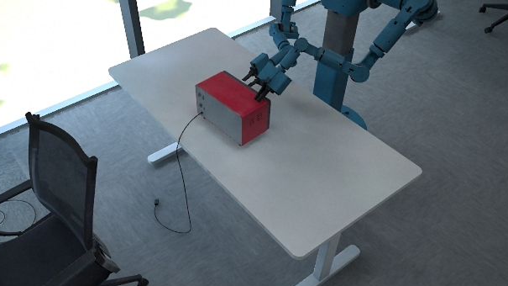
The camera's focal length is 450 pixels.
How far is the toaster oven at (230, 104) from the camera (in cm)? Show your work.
Actual span ≈ 38.8 cm
Opposite edges: (200, 81), (265, 131)
Span in the image = √((265 − 200)² + (131 − 81)²) = 82 px
Distance = focal length × actual span ÷ span in the image = 450 × 38.8 ÷ 82 = 212.9 cm
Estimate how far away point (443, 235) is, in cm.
265.4
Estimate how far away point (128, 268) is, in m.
2.553
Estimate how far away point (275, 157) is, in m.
2.094
